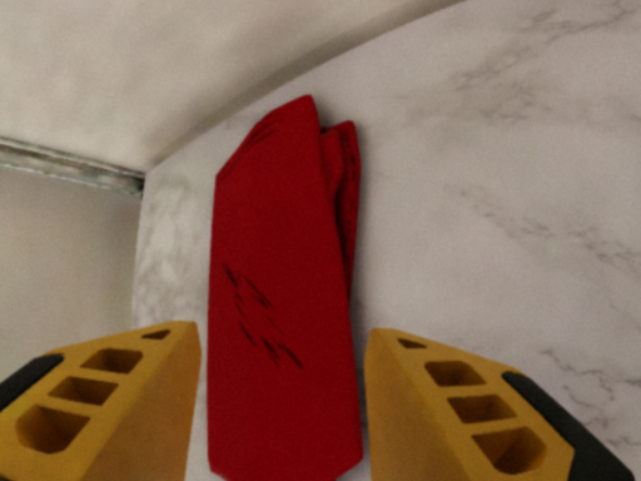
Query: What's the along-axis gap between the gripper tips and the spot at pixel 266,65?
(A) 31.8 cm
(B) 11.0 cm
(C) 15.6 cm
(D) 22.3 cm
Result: (D)
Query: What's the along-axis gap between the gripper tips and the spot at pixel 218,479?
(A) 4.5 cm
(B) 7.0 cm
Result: (A)
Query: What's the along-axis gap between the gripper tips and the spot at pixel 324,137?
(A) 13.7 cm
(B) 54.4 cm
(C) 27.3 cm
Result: (A)
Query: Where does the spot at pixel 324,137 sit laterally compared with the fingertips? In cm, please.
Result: 2.0 cm right
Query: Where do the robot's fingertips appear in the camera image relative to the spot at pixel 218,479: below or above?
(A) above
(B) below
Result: (A)
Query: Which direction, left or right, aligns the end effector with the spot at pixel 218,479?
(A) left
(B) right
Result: (A)
